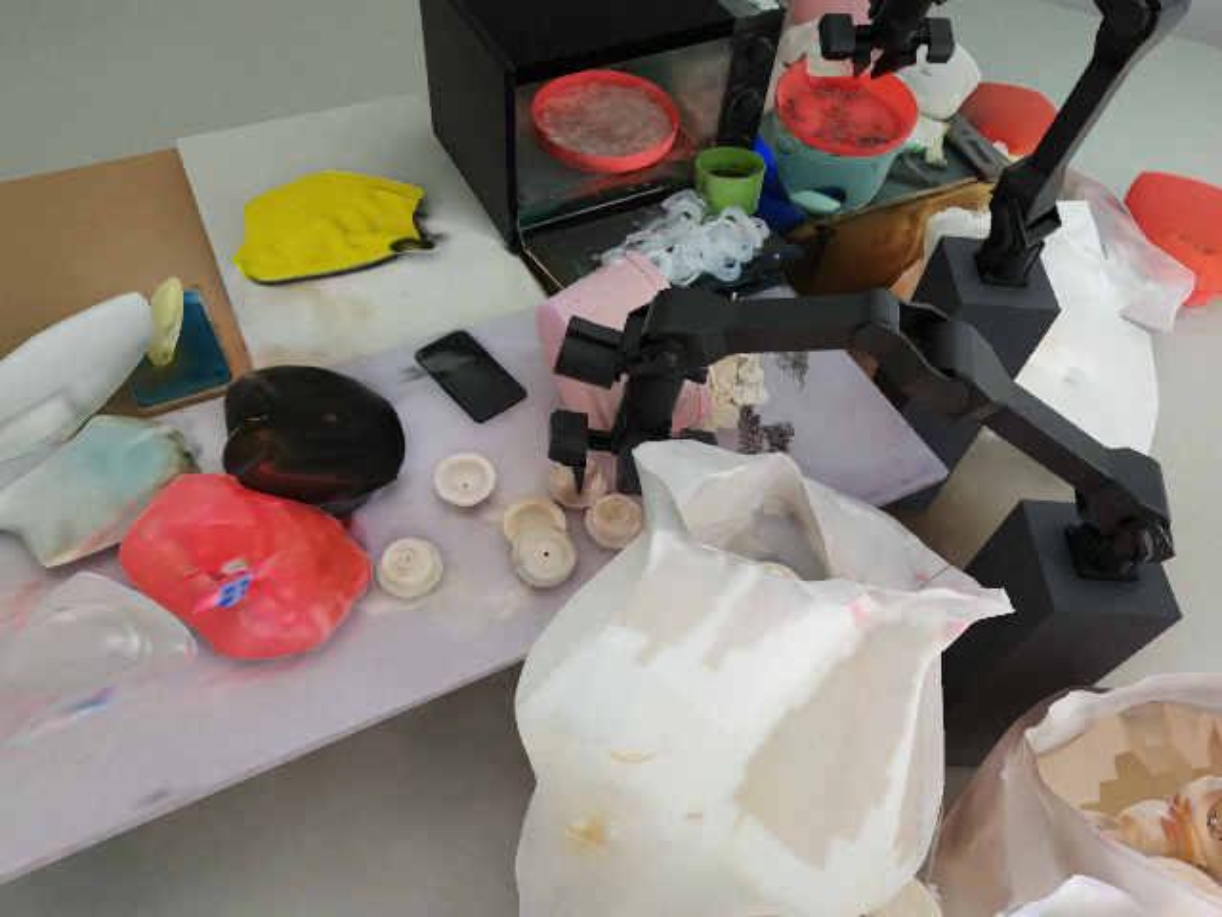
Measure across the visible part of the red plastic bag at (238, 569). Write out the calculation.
True size ≈ 16.5 cm
Edges: (194, 626), (293, 500)
Size in pixels = √((293 − 194)² + (626 − 500)²) = 160 px
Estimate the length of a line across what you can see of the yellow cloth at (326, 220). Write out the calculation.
True size ≈ 25.3 cm
Edges: (246, 237), (417, 202)
Size in pixels = √((417 − 246)² + (237 − 202)²) = 175 px
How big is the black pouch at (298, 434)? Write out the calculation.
True size ≈ 21.3 cm
Edges: (227, 432), (404, 438)
Size in pixels = √((404 − 227)² + (438 − 432)²) = 177 px
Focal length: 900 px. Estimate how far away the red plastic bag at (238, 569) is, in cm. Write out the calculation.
Distance from the camera = focal length × true size / size in pixels = 900 × 16.5 / 160 = 92.8 cm
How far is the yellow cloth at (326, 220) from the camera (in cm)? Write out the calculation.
Distance from the camera = focal length × true size / size in pixels = 900 × 25.3 / 175 = 130.1 cm
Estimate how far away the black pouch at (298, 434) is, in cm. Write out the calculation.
Distance from the camera = focal length × true size / size in pixels = 900 × 21.3 / 177 = 108.3 cm
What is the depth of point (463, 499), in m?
1.04
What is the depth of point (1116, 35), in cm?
96.9
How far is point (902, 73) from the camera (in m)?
1.61
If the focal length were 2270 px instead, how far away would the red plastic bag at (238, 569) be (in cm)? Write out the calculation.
Distance from the camera = focal length × true size / size in pixels = 2270 × 16.5 / 160 = 234.1 cm
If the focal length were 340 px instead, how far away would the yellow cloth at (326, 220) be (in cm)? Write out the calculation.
Distance from the camera = focal length × true size / size in pixels = 340 × 25.3 / 175 = 49.2 cm
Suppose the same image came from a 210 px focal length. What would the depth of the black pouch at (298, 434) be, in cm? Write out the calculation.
Distance from the camera = focal length × true size / size in pixels = 210 × 21.3 / 177 = 25.3 cm
